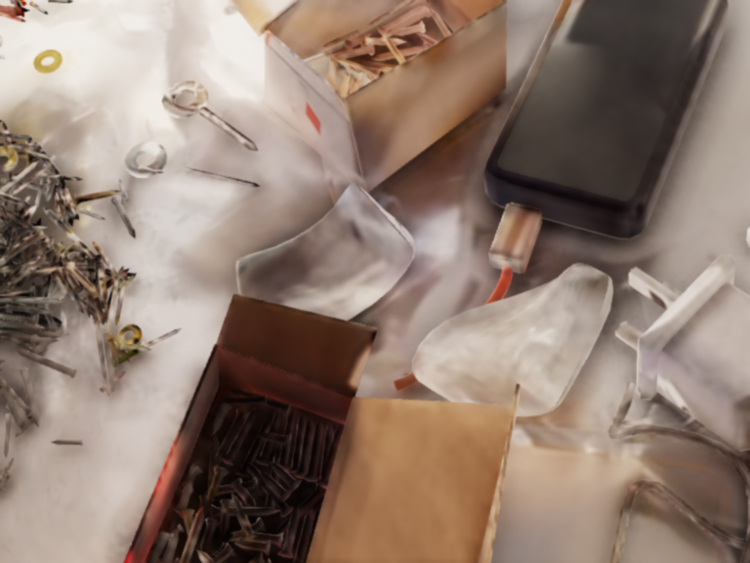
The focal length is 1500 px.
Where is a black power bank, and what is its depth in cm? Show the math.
Location: (618, 122)
Edges: (529, 69), (684, 131)
Span in pixels = √((684 - 529)² + (131 - 69)²) = 167 px
Real span ≈ 6.6 cm
Distance from the camera = focal length × real span / span in pixels = 1500 × 6.6 / 167 = 59.3 cm
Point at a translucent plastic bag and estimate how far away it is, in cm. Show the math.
Location: (482, 364)
Edges: (435, 392), (606, 318)
Span in pixels = √((606 - 435)² + (392 - 318)²) = 186 px
Real span ≈ 6.8 cm
Distance from the camera = focal length × real span / span in pixels = 1500 × 6.8 / 186 = 54.8 cm
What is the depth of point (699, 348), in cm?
50.9
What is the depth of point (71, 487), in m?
0.54
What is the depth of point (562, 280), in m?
0.54
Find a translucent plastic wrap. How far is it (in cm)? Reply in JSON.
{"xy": [350, 268], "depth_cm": 57.0}
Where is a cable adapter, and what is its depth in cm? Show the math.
Location: (517, 217)
Edges: (490, 249), (528, 262)
Span in pixels = √((528 - 490)² + (262 - 249)²) = 40 px
Real span ≈ 1.5 cm
Distance from the camera = focal length × real span / span in pixels = 1500 × 1.5 / 40 = 56.2 cm
